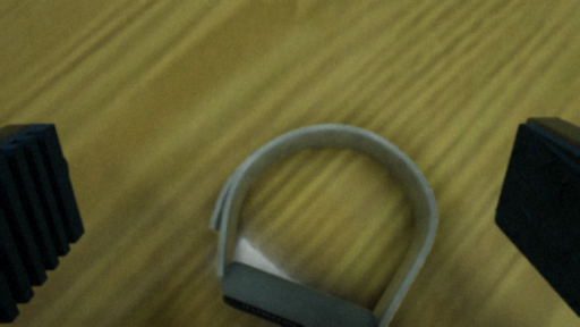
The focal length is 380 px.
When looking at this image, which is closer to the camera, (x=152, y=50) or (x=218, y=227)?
(x=218, y=227)

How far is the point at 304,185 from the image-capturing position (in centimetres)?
13.7

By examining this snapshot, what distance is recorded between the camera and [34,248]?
0.064 metres

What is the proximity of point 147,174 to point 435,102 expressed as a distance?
111 millimetres

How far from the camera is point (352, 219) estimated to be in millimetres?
133

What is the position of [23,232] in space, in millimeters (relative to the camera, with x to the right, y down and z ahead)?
(-43, 11, 62)

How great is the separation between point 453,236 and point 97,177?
128 millimetres

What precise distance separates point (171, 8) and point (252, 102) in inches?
2.24

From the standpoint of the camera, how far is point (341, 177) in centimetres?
13.7

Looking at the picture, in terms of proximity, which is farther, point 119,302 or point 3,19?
point 3,19

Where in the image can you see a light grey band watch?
(264, 298)

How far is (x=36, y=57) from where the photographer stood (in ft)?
0.510

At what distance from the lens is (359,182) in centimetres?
13.7

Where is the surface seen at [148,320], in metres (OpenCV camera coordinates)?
(-0.046, 0.051, 0.124)

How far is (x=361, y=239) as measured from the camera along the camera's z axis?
5.14 inches

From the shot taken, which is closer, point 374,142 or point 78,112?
point 374,142

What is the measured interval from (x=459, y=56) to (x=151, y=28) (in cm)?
12.6

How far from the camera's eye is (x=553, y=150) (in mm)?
62
